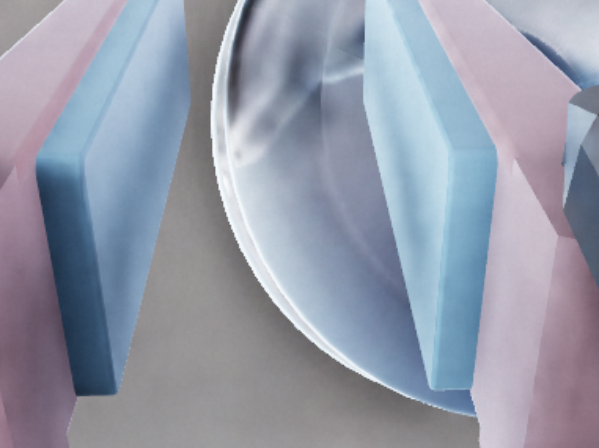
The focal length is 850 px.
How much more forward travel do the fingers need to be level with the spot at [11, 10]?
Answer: approx. 2.0 cm
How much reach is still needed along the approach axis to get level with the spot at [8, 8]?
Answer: approx. 2.0 cm
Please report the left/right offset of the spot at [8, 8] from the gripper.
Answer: 3.9 cm left
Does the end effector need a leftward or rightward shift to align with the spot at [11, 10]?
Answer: left
